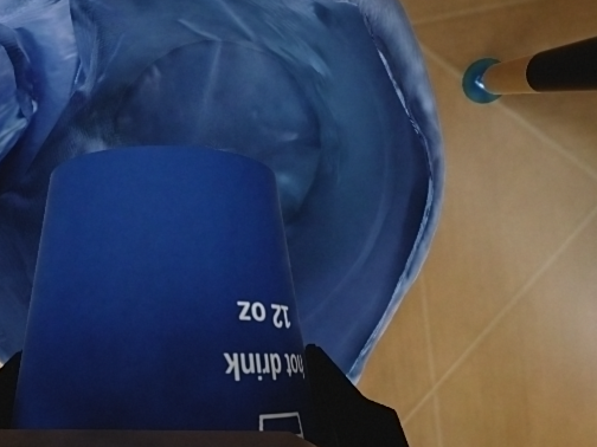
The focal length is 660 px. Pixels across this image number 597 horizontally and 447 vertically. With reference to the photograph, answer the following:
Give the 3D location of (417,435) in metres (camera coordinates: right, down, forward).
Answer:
(0.096, 0.175, 0.546)

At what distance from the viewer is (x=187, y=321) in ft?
0.426

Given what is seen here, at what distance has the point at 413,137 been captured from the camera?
0.935 ft

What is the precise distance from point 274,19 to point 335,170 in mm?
110

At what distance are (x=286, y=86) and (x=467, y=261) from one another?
0.621 ft

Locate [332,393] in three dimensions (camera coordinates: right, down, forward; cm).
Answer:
(0.7, 3.8, 14.6)

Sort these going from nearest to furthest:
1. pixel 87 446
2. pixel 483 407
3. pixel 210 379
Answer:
pixel 87 446, pixel 210 379, pixel 483 407

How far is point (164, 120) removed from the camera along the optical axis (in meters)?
0.483

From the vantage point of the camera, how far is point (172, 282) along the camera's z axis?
5.19 inches

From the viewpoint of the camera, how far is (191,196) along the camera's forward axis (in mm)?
140

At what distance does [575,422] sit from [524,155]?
0.220m

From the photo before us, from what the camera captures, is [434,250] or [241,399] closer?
[241,399]

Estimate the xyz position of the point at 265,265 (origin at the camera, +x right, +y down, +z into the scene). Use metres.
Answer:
(-0.008, 0.009, 0.147)

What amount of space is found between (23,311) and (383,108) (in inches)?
7.89

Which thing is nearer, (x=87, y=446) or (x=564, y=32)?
(x=87, y=446)

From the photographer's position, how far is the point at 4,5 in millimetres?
263

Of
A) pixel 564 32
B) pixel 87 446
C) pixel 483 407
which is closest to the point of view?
pixel 87 446

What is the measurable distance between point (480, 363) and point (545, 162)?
0.522ft

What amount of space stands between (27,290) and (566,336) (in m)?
0.406

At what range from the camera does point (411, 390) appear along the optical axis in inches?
21.19

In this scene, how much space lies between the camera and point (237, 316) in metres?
0.136

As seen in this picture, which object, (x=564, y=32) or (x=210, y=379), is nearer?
(x=210, y=379)

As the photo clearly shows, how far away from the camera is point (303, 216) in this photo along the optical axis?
48.2 cm
